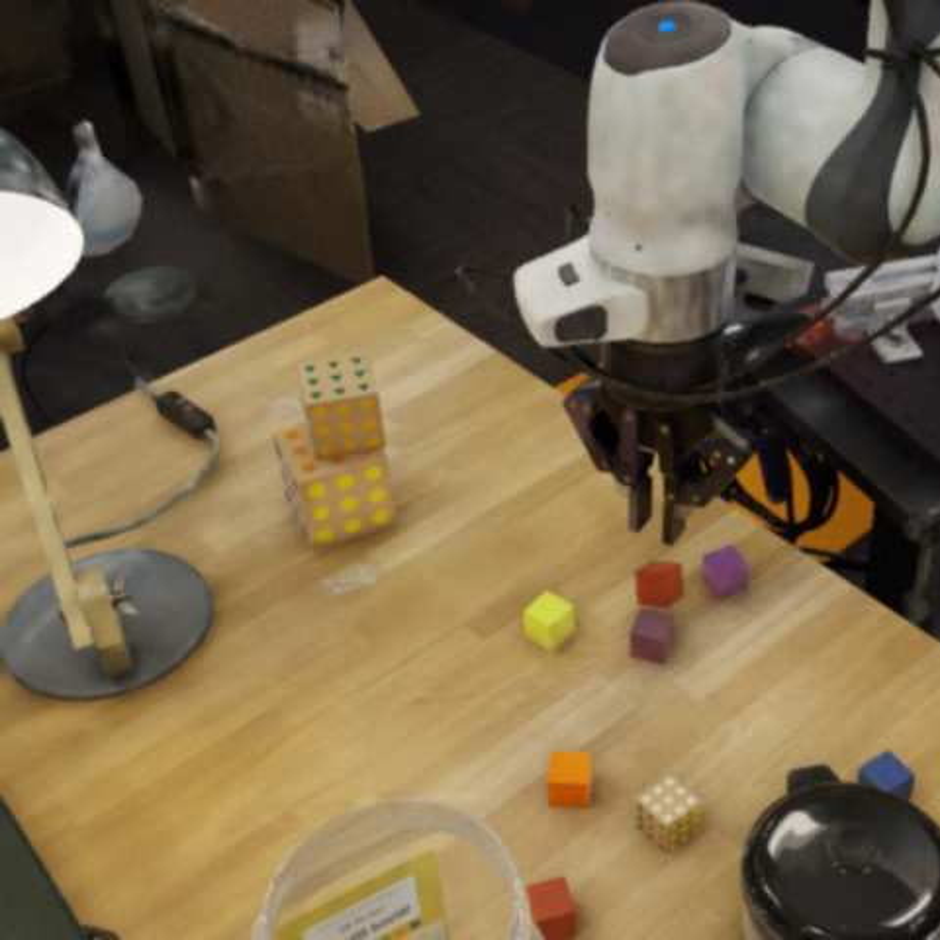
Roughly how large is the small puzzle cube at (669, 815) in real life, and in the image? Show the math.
Real size ≈ 4.2 cm
Opposite edges: (645, 791), (691, 837)
Size in the image = sqrt((691 - 645)^2 + (837 - 791)^2) = 65 px
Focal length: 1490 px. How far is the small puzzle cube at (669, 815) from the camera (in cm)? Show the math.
Distance = focal length * real size / size in the image = 1490 * 4.2 / 65 = 96.3 cm
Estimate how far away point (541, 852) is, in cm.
93.3
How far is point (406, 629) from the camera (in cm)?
108.3
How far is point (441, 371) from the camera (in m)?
1.33
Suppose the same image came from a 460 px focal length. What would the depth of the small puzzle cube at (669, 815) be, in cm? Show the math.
Distance = focal length * real size / size in the image = 460 * 4.2 / 65 = 29.7 cm
